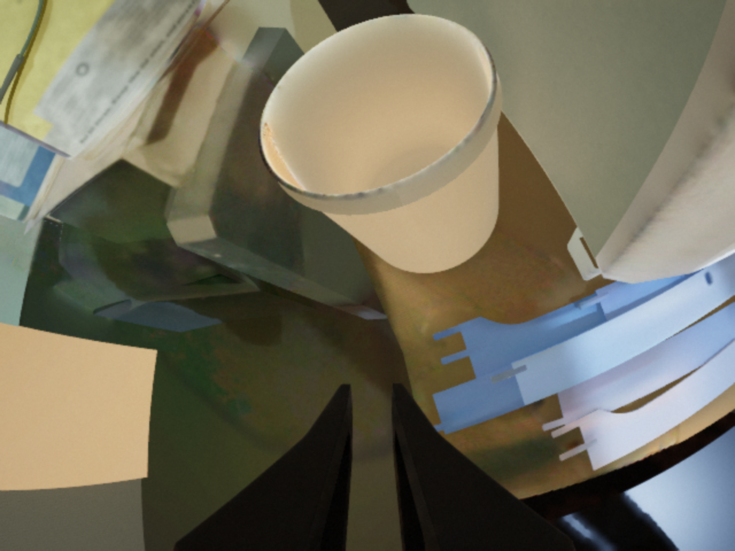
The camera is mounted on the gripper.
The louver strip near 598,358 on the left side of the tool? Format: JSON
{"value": false}
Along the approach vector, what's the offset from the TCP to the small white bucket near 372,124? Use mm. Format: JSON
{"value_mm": 175}
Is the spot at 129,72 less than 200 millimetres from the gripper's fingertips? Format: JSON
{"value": false}
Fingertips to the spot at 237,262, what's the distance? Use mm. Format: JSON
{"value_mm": 352}
